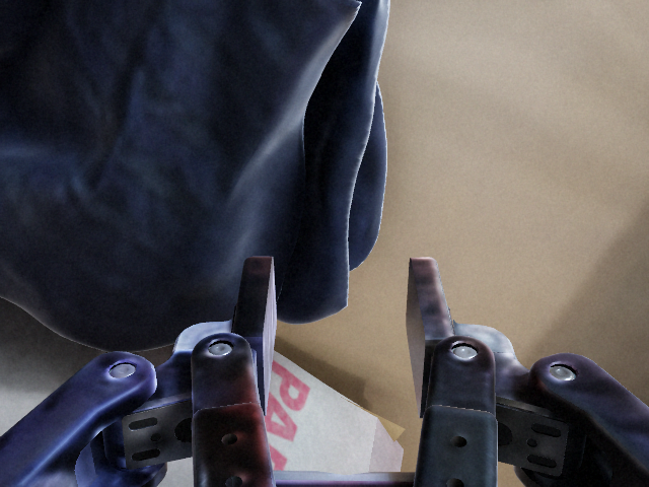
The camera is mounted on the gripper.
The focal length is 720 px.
Measure point (633, 384) to point (70, 120), straight line.
a. 302 millimeters
b. 177 millimeters
c. 61 millimeters
d. 104 millimeters
=> a
depth of point (633, 384)
a. 634 millimeters
b. 366 millimeters
=> b
Say how far point (124, 21) is from point (299, 31).
a. 20 millimeters
b. 13 millimeters
c. 30 millimeters
d. 45 millimeters
=> d
From the camera's point of view, is point (646, 457) more than 200 millimeters away?
a. Yes
b. No
=> b
Give me the range from the camera to point (299, 31).
a. 171 millimeters
b. 336 millimeters
c. 86 millimeters
d. 44 millimeters
=> a
Depth ordering question: point (618, 222) in front of point (185, 288) relative to the camera?
a. No
b. Yes
=> a
Give the depth of point (70, 120) relative to the camera.
a. 388 millimeters
b. 748 millimeters
c. 201 millimeters
=> c
